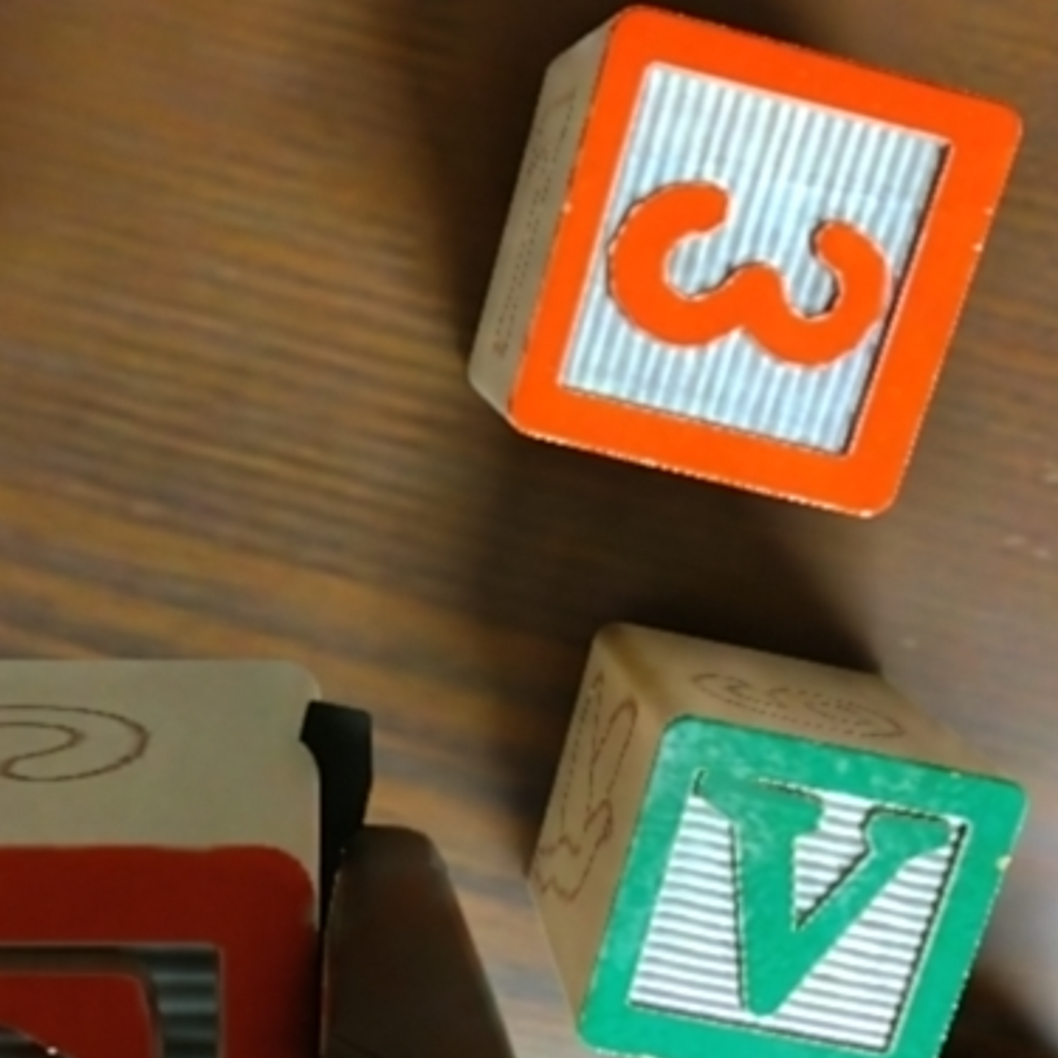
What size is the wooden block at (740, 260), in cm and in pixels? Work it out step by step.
Physical span: about 3.6 cm
Edge pixels: (513, 200), (955, 318)
Span in pixels = sqrt((955 - 513)^2 + (318 - 200)^2) = 457 px
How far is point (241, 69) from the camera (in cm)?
13.3
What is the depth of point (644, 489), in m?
0.144
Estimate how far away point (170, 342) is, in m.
0.140
